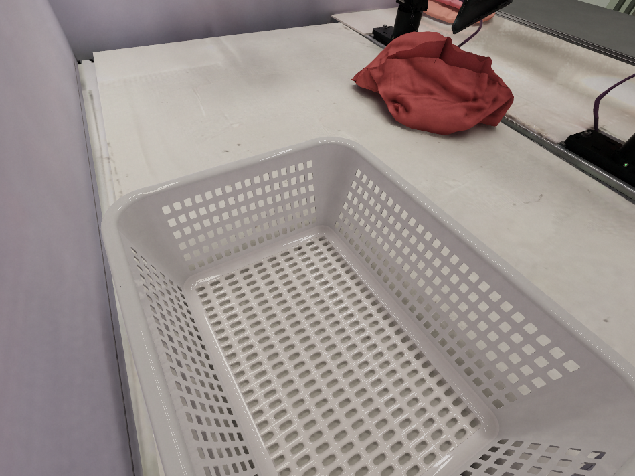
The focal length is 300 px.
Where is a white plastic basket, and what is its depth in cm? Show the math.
Pixel: (592, 410)
Endpoints: (157, 449), (590, 330)
Span in the image = √((590 − 157)² + (449 − 330)²) = 449 px
Physical span ≈ 27.2 cm
Distance from the camera = focal length × physical span / span in the image = 300 × 27.2 / 449 = 18.2 cm
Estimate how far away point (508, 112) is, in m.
0.588
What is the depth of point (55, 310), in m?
0.216
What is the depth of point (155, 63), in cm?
70.6
